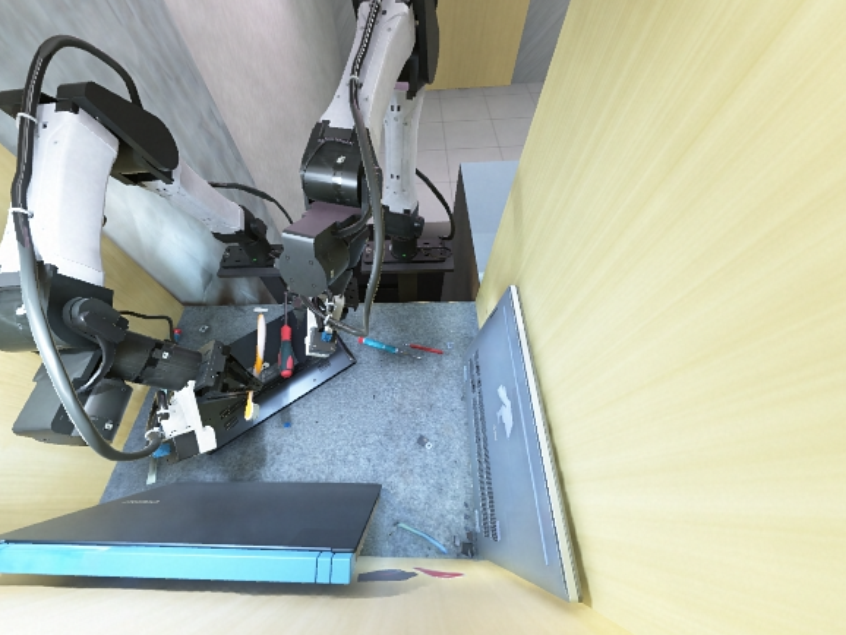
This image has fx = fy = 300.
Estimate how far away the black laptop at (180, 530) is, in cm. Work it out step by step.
True size: about 35.7 cm
Edge pixels: (13, 529), (367, 533)
Size in the image = sqrt((367 - 13)^2 + (533 - 529)^2) = 354 px
Depth = focal length * true size / size in the image = 300 * 35.7 / 354 = 30.3 cm
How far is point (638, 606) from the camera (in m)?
0.192
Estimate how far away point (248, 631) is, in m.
0.191
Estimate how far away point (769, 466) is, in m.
0.122
